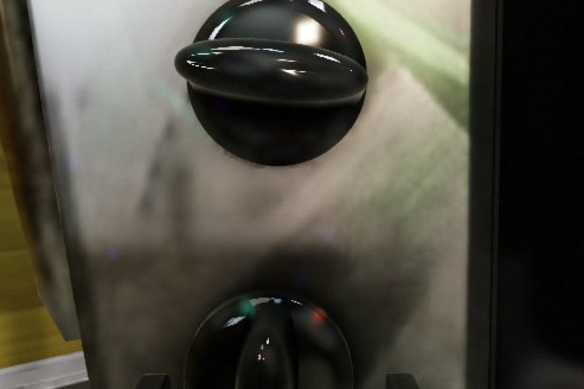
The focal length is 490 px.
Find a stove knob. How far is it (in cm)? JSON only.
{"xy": [238, 69], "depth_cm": 10.2}
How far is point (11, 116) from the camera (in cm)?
24.7
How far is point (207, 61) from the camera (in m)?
0.103
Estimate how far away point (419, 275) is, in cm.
13.4
